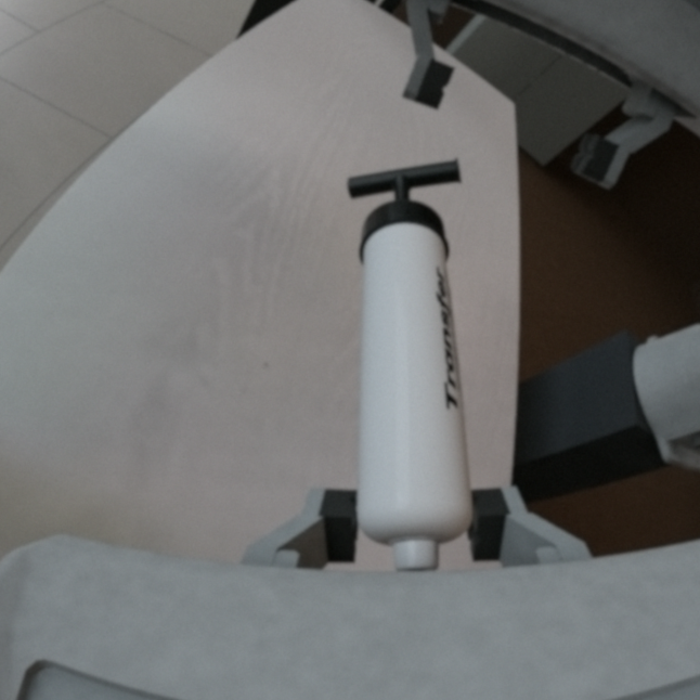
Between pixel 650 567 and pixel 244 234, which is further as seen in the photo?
pixel 244 234

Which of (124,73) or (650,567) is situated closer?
(650,567)

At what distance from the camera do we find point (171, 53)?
58.43 inches

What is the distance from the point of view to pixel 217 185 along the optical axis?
38.1 cm

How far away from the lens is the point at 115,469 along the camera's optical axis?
257 mm

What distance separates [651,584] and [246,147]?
1.486 feet

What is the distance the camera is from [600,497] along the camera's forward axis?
164.9 centimetres

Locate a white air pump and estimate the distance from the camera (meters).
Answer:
(399,258), 0.170 meters

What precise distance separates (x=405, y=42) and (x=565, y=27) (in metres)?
0.740

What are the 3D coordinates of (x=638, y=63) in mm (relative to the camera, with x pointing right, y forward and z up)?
(101, 121, 105)

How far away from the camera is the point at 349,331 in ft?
1.273

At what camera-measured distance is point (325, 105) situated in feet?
1.660

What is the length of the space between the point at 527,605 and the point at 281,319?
0.308 metres

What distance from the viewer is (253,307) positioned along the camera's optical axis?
352 millimetres

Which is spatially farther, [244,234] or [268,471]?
[244,234]

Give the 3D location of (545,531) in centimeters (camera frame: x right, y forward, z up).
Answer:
(5.0, 10.7, -4.8)

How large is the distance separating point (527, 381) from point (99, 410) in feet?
1.919

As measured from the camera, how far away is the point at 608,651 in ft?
0.196
